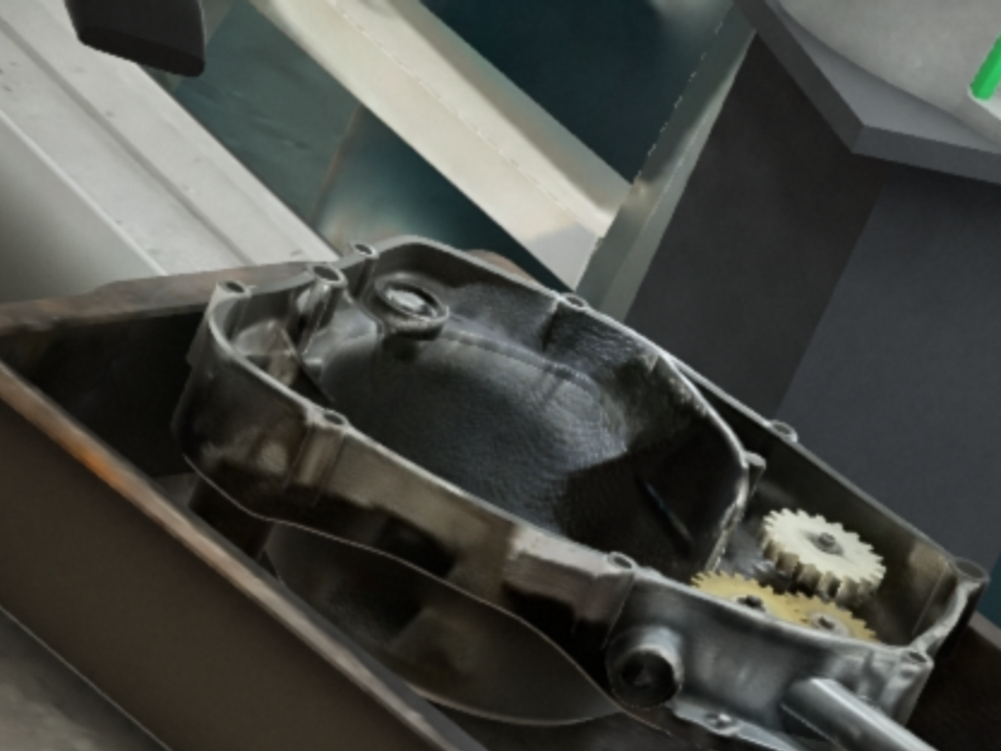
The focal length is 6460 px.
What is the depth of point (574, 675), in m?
1.997
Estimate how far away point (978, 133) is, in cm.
247.4
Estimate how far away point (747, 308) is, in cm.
258.9
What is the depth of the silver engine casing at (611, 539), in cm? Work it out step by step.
Physical size ≈ 24.2 cm
Endpoints: (189, 375), (933, 665)
Apparent size = √((933 - 189)² + (665 - 375)²) = 799 px
Distance from the camera = focal length · physical size / apparent size = 6460 · 24.2 / 799 = 195.7 cm
